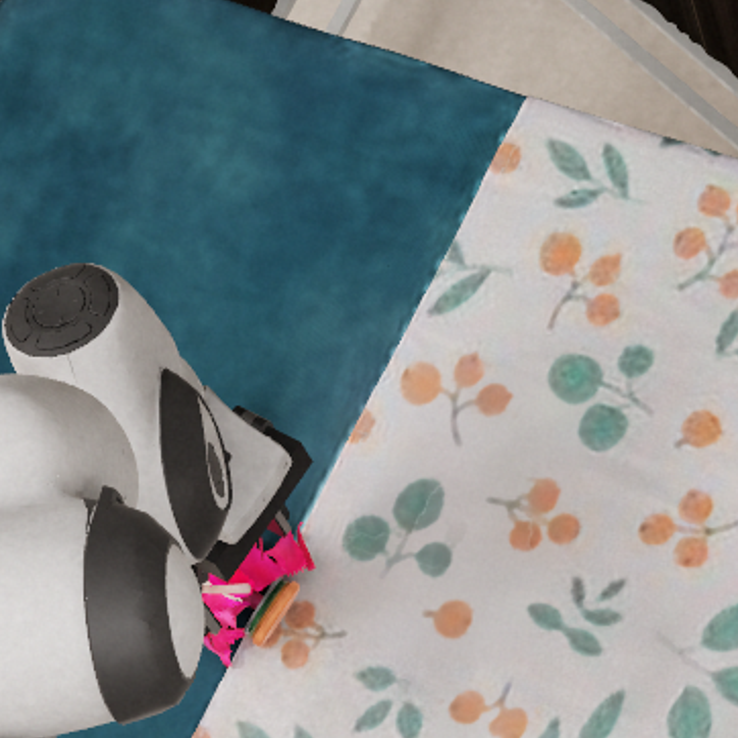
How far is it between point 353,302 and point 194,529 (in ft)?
1.556

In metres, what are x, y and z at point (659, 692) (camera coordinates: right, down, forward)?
(0.179, 0.199, 3.351)

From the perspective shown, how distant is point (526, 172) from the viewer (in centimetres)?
352.9

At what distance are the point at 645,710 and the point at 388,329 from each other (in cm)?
32.2

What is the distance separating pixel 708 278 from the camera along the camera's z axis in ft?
11.380

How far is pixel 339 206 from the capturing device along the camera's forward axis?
354.6cm

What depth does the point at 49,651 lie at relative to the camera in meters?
2.660

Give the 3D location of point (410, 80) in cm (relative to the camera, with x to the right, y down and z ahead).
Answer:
(2.7, -18.9, 357.7)

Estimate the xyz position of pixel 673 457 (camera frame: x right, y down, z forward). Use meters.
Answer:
(0.192, 0.056, 3.418)

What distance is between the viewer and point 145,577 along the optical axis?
2665mm

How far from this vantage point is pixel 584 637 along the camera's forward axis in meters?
3.377

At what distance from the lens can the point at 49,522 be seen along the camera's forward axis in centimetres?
269.7

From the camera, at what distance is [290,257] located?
353.7 centimetres

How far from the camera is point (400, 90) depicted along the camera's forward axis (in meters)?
3.575
